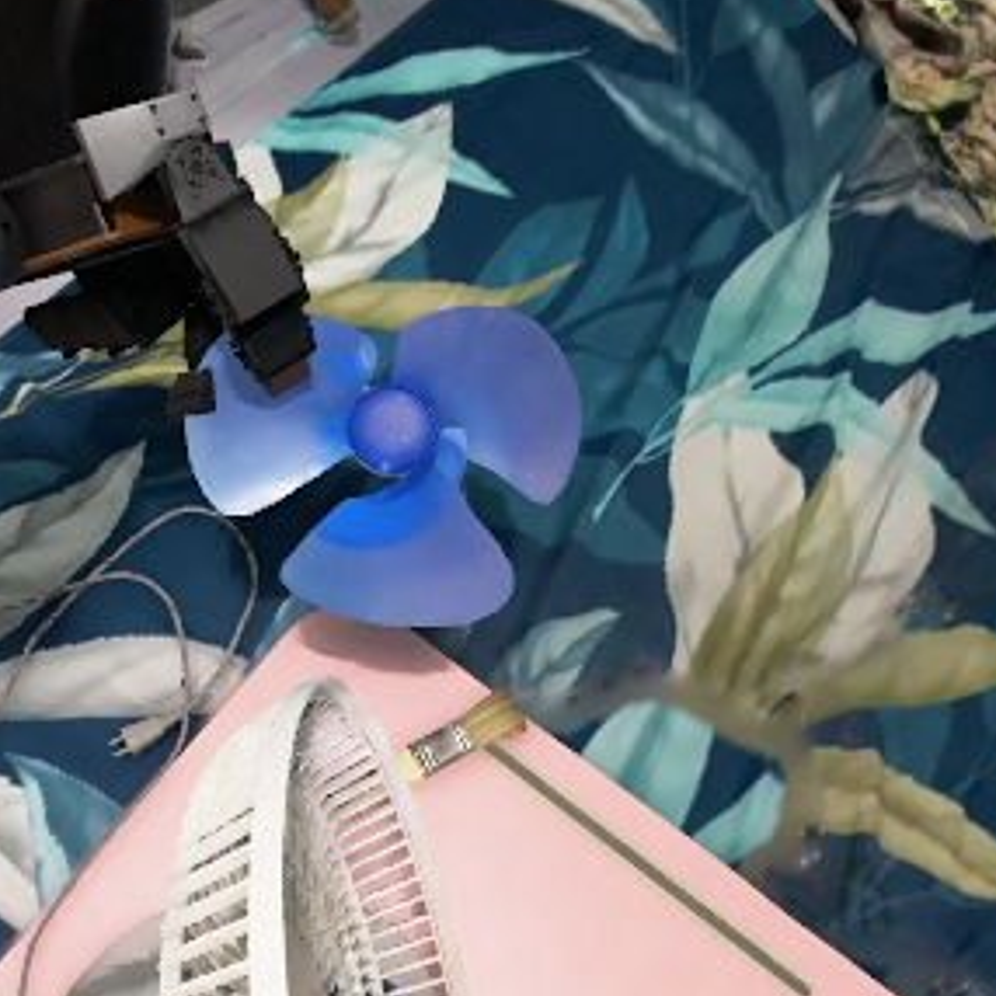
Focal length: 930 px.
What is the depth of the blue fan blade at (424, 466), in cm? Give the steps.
Physical size ≈ 20.7 cm
Edge pixels: (192, 466), (570, 466)
Apparent size = 570 − 192 = 378 px
Depth = focal length × physical size ÷ apparent size = 930 × 20.7 ÷ 378 = 50.9 cm
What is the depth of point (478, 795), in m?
0.654
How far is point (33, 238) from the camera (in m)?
0.387
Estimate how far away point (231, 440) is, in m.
0.497
